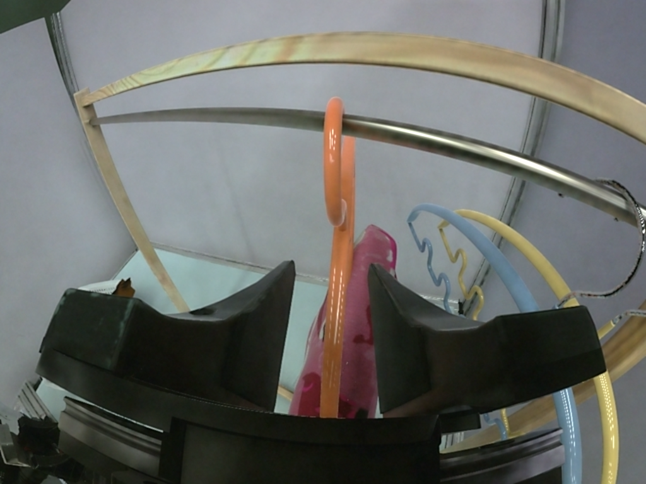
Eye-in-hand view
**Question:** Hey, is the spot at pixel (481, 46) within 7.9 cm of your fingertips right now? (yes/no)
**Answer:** No.

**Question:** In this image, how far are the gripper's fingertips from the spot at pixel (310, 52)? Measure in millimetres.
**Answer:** Around 97 mm.

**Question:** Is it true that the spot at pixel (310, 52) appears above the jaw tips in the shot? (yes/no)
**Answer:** Yes.

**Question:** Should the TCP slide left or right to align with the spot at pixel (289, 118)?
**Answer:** Left.

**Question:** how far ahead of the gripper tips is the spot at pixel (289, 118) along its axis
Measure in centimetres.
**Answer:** Around 3.8 cm.

